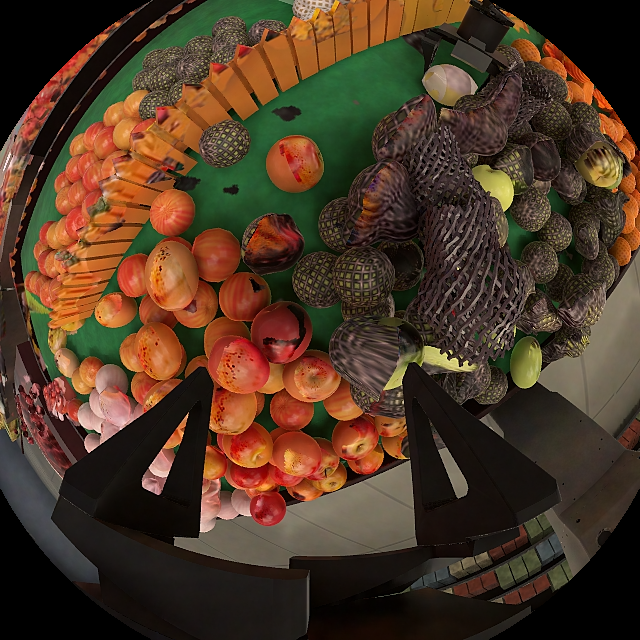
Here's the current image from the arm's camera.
Q: Does the pale rounded fruit at pixel [444, 85] or the dark net sleeve at pixel [465, 172] sit farther from the camera?
A: the pale rounded fruit
Q: What's the camera's distance to the dark streaked fruit at pixel [375, 359]?
A: 17.8 cm
Q: What's the distance to the point at [301, 436] from the camera position?
A: 34.3 cm
Q: Tell me whether the point at [489, 405] is closer to the camera than the point at [245, 77]. (yes/no)
A: no
